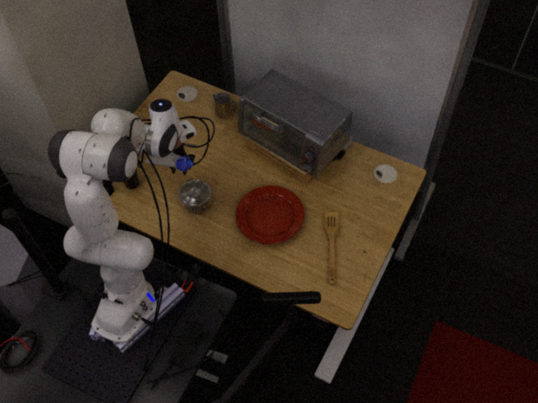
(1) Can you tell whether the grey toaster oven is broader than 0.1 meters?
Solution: yes
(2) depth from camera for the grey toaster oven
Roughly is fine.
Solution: roughly 2.3 meters
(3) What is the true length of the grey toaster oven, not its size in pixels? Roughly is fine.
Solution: roughly 0.4 meters
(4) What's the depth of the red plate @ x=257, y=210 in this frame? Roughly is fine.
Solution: roughly 2.3 meters
